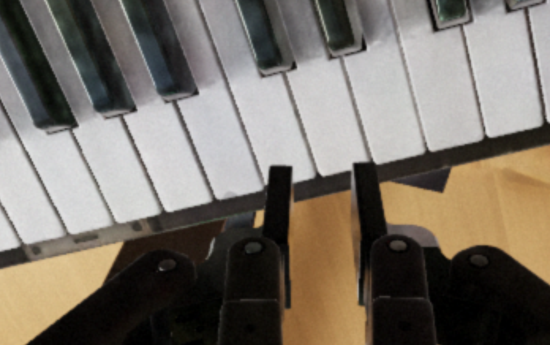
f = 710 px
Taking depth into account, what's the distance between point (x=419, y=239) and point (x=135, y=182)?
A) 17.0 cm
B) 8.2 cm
A) 17.0 cm
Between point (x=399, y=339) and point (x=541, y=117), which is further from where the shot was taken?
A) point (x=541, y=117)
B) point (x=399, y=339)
A) point (x=541, y=117)
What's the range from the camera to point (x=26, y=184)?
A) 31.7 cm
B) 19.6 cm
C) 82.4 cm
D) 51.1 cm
A) 31.7 cm
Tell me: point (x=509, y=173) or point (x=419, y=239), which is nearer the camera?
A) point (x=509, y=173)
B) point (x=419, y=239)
B) point (x=419, y=239)
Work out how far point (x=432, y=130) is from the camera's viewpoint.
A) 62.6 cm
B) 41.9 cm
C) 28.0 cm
C) 28.0 cm
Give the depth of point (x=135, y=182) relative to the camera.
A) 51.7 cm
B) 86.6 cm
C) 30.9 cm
C) 30.9 cm
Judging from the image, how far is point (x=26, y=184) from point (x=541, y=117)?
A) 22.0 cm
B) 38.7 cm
A) 22.0 cm
